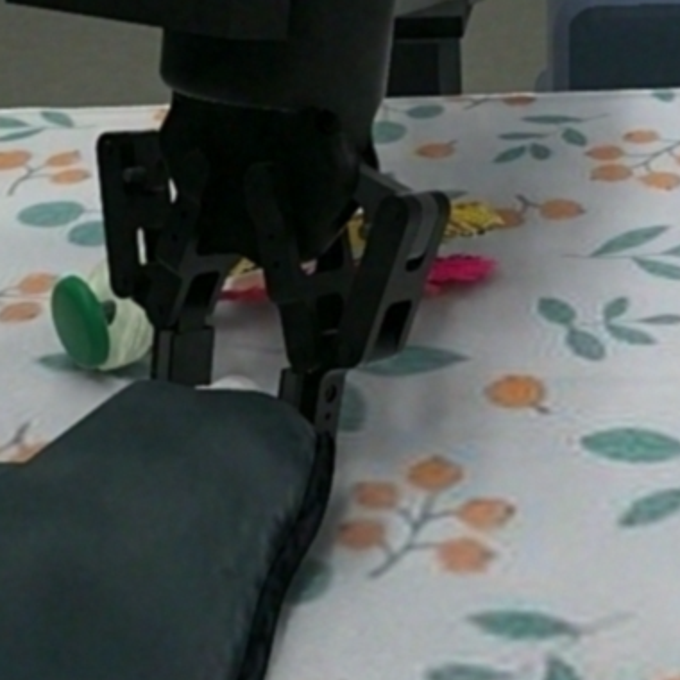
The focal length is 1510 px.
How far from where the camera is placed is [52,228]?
0.72 meters

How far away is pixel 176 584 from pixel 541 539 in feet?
0.40

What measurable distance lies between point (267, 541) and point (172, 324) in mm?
106

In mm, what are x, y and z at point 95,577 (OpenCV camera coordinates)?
(-68, 66, 416)

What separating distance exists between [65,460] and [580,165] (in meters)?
0.38

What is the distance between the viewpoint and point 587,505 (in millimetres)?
492

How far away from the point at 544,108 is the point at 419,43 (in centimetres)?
15.5

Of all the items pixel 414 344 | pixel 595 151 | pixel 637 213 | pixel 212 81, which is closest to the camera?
pixel 212 81

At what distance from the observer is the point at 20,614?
40.4 cm

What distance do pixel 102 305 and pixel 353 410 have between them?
0.364 feet

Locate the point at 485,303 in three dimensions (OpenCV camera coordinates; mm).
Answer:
(60, -15, 625)

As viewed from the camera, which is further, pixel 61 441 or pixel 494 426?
pixel 494 426

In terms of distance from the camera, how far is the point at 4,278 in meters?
0.68

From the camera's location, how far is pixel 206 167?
49.3 centimetres

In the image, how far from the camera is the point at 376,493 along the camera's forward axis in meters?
0.51

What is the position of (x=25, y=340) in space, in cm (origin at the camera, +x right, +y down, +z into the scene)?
(-13.0, 0.0, 62.2)

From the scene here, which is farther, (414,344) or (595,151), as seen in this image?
(595,151)

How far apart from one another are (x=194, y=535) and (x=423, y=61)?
58.0cm

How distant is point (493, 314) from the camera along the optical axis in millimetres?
616

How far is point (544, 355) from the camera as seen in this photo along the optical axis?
1.911 feet

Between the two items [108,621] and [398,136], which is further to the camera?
[398,136]

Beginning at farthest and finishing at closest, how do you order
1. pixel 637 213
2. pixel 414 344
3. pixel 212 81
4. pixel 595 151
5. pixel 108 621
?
pixel 595 151, pixel 637 213, pixel 414 344, pixel 212 81, pixel 108 621

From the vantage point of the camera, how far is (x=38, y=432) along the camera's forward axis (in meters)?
0.56
